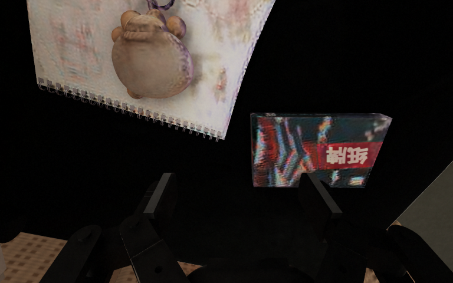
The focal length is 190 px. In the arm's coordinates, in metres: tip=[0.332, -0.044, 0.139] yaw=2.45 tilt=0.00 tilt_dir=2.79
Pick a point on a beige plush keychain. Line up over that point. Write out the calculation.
Beige plush keychain: at (169, 65)
Going straight down, the gripper lands at: (232, 126)
Gap right in the picture ~ -0.056 m
Gap up in the picture ~ 0.072 m
Picture right, in the arm's axes = (cos(yaw), sin(yaw)) = (cos(2.45), sin(2.45)) = (-0.770, 0.638)
Picture up, in the arm's axes = (-sin(yaw), cos(yaw)) = (-0.638, -0.770)
Move = gap right * picture right + gap up * picture up = -0.056 * (-0.770, 0.638) + 0.072 * (-0.638, -0.770) = (-0.003, -0.091) m
Target = tip + move = (0.332, -0.044) + (-0.003, -0.091) = (0.329, -0.135) m
Length of the move = sqrt((-0.003)**2 + (-0.091)**2) = 0.091 m
Lined up before the move (within 0.02 m)? 0.091 >= 0.02, so no
